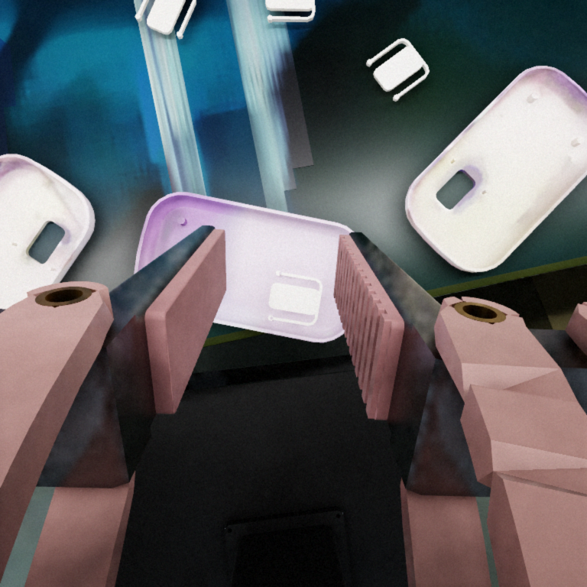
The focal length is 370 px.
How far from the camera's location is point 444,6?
15.7 cm

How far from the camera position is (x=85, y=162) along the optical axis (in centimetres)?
15.1

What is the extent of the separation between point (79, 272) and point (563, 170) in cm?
20.5

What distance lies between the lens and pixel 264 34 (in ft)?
0.505

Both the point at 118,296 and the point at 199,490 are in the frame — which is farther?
the point at 199,490

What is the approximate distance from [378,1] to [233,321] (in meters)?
0.148

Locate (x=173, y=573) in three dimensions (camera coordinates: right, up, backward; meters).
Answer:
(-0.177, -0.411, -0.540)

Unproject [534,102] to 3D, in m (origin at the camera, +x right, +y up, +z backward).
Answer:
(0.101, 0.080, -0.154)

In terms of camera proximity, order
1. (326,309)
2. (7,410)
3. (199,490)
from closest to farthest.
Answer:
(7,410) < (326,309) < (199,490)

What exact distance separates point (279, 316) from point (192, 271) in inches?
3.10

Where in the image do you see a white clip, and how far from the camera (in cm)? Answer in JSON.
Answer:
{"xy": [276, 4], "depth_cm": 15.0}

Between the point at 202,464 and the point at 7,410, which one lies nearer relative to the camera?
the point at 7,410

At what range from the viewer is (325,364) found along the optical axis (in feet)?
2.379

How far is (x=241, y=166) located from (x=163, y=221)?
0.128 ft

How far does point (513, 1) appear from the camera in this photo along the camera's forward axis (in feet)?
0.517

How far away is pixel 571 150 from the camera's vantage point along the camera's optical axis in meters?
0.154

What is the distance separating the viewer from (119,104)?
0.152 m

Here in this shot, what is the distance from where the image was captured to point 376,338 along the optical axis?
0.205ft

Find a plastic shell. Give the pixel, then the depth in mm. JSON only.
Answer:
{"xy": [514, 141], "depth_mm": 153}
